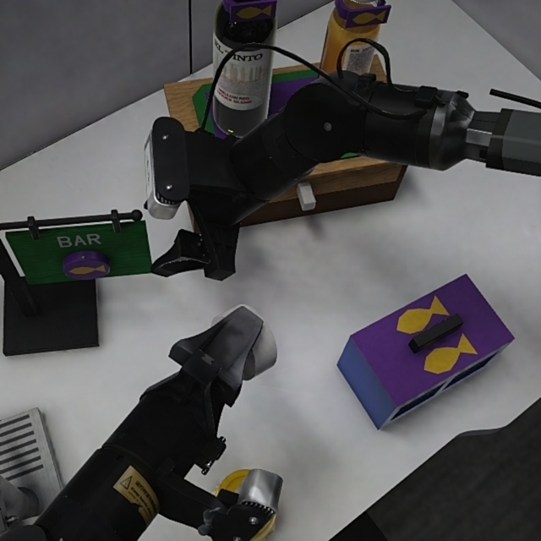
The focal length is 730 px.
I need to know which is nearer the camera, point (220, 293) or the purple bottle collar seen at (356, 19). purple bottle collar seen at (356, 19)
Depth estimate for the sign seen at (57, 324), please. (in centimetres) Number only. 79.5
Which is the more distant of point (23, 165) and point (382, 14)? point (23, 165)
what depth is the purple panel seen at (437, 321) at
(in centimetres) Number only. 74.4
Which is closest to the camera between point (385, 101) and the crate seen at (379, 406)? point (385, 101)
